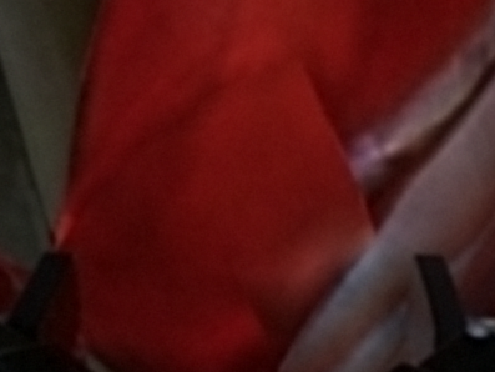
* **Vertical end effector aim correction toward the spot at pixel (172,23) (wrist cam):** Up
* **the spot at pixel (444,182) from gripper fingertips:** 6.0 centimeters
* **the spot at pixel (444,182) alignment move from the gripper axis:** Right 5.4 centimeters; up 2.4 centimeters
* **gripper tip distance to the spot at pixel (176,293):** 2.8 centimeters
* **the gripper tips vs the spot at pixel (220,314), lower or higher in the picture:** Higher
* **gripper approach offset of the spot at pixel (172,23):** 1.9 centimeters
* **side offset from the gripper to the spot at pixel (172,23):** Left 1.9 centimeters
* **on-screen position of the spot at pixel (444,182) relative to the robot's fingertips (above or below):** Above
